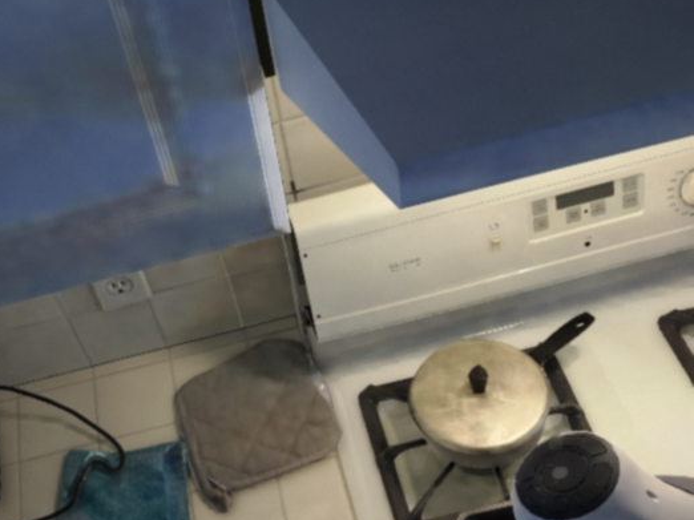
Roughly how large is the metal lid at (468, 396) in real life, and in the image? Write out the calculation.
Real size ~ 16.1 cm
Edge pixels: (409, 396), (550, 396)
Apparent size = 550 - 409 = 141 px
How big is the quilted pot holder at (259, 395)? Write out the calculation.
Real size ~ 20.8 cm
Edge pixels: (187, 457), (325, 380)
Apparent size = sqrt((325 - 187)**2 + (457 - 380)**2) = 158 px
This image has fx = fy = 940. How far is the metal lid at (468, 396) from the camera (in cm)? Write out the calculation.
Distance from the camera = focal length * real size / apparent size = 940 * 16.1 / 141 = 107.3 cm
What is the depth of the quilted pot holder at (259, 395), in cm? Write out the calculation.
Distance from the camera = focal length * real size / apparent size = 940 * 20.8 / 158 = 123.7 cm
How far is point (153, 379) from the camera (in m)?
1.303
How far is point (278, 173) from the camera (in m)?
0.742
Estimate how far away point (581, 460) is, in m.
0.606
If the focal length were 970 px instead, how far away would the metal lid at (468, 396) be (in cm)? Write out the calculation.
Distance from the camera = focal length * real size / apparent size = 970 * 16.1 / 141 = 110.8 cm
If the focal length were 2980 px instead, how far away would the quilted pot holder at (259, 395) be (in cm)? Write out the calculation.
Distance from the camera = focal length * real size / apparent size = 2980 * 20.8 / 158 = 392.3 cm
